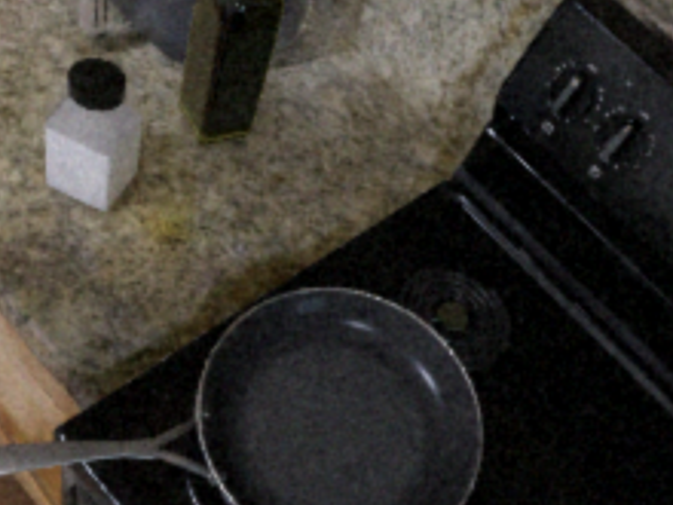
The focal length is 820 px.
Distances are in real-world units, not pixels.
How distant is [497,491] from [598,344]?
248mm

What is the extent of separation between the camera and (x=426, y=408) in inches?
32.98

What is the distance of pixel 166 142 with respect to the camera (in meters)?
1.032

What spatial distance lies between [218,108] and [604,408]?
56.9 cm

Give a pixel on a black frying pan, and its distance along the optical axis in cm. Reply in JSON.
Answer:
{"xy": [325, 472], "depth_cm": 77.3}

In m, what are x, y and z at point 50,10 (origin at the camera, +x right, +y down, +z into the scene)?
(-0.360, -0.306, 1.101)

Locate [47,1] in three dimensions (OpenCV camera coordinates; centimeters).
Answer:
(-36.6, -32.0, 110.9)

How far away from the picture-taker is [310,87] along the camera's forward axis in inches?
45.48

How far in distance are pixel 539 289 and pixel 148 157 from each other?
49.8cm

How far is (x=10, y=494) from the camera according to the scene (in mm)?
1625

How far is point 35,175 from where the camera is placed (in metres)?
0.955

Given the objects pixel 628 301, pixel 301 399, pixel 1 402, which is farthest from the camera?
pixel 1 402

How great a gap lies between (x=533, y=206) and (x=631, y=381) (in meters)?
0.241

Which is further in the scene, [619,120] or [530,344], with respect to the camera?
[530,344]

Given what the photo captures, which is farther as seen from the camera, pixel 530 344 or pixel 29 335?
pixel 530 344

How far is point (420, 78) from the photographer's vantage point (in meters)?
1.153

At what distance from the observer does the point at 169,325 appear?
0.894 meters

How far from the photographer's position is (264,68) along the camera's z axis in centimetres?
97.0
